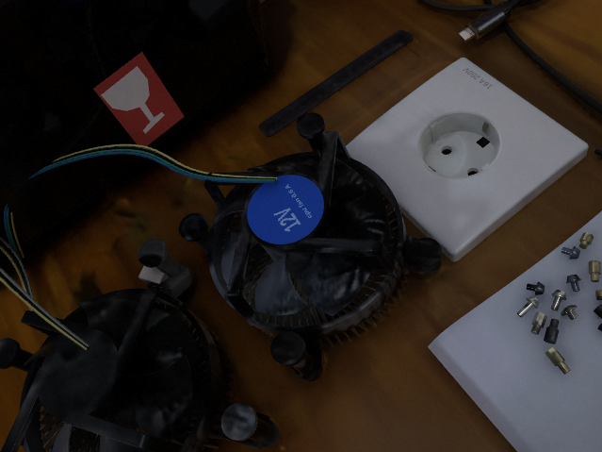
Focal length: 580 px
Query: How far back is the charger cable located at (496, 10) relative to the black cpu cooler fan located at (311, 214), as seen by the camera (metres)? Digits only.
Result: 0.076
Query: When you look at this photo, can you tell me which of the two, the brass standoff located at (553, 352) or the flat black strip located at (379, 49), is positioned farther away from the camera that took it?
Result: flat black strip
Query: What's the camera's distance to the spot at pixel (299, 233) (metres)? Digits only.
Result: 0.235
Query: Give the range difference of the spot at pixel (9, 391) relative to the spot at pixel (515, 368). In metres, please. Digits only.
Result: 0.061
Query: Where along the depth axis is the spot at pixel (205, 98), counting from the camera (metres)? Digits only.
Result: 0.323
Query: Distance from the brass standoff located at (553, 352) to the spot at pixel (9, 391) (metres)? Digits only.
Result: 0.267
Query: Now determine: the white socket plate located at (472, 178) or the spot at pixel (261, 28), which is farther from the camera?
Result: spot at pixel (261, 28)
